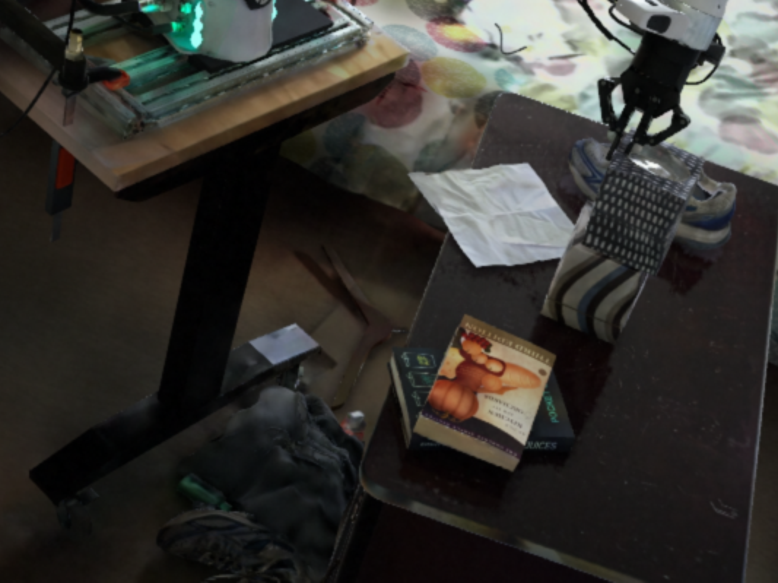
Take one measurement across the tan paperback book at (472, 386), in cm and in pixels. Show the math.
Physical span ≈ 13.1 cm
Opposite edges: (438, 372), (535, 413)
Span in pixels = √((535 - 438)² + (413 - 372)²) = 105 px
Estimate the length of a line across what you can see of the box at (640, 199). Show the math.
Physical span ≈ 11.4 cm
Opposite edges: (601, 183), (681, 217)
Span in pixels = √((681 - 601)² + (217 - 183)²) = 87 px
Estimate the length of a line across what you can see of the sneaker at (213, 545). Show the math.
Physical span ≈ 22.8 cm
Opposite edges: (157, 545), (294, 545)
Span in pixels = 294 - 157 = 137 px
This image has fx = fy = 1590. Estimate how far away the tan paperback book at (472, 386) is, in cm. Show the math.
Distance = focal length · physical span / span in pixels = 1590 · 13.1 / 105 = 198.4 cm
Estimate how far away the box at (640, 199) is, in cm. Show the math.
Distance = focal length · physical span / span in pixels = 1590 · 11.4 / 87 = 208.3 cm
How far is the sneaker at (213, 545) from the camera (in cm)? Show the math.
Distance = focal length · physical span / span in pixels = 1590 · 22.8 / 137 = 264.6 cm
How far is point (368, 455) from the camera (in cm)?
192.8
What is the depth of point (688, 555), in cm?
194.5
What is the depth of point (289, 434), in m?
2.809
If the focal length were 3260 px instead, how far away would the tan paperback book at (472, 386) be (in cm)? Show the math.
Distance = focal length · physical span / span in pixels = 3260 · 13.1 / 105 = 406.7 cm
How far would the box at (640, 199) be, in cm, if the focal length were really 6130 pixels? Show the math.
Distance = focal length · physical span / span in pixels = 6130 · 11.4 / 87 = 803.2 cm
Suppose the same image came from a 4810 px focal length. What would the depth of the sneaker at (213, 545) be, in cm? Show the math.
Distance = focal length · physical span / span in pixels = 4810 · 22.8 / 137 = 800.5 cm
